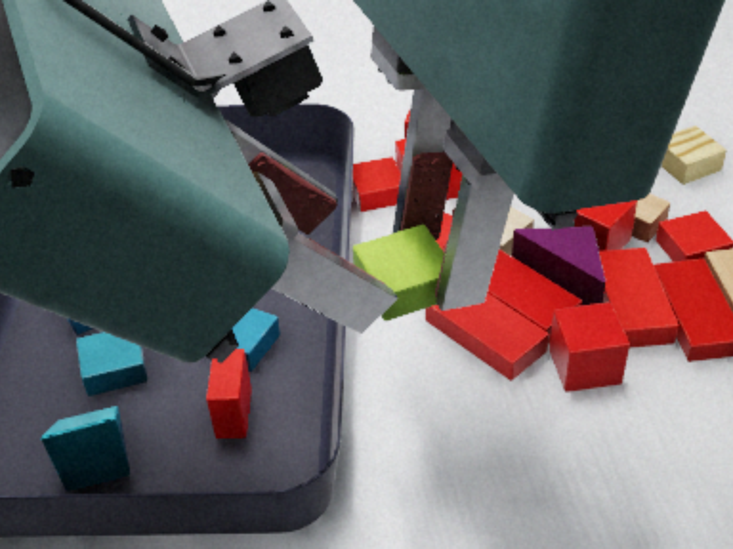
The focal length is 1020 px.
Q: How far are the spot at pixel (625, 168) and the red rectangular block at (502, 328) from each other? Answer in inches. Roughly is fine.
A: 9
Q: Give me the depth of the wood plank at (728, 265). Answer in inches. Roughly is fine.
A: 21
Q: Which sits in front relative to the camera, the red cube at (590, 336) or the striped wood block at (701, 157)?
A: red cube
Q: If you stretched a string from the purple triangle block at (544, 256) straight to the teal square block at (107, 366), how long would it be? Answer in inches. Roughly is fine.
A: 9
